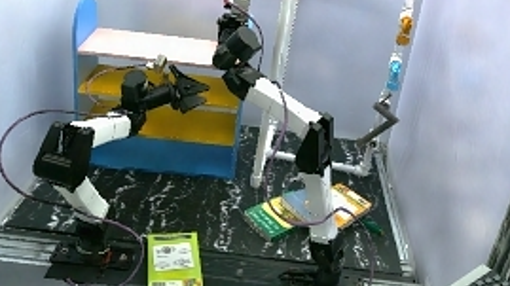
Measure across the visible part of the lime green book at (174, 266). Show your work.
Real size ~ 13.1 cm
Opposite edges: (147, 266), (200, 266)
Apparent size = 200 - 147 = 53 px
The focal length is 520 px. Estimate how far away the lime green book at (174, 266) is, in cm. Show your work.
Depth = focal length * real size / apparent size = 520 * 13.1 / 53 = 128.5 cm
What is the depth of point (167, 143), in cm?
185.9
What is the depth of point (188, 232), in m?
1.483
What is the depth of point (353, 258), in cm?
148.3
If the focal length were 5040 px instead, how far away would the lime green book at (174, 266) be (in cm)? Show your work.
Depth = focal length * real size / apparent size = 5040 * 13.1 / 53 = 1245.7 cm
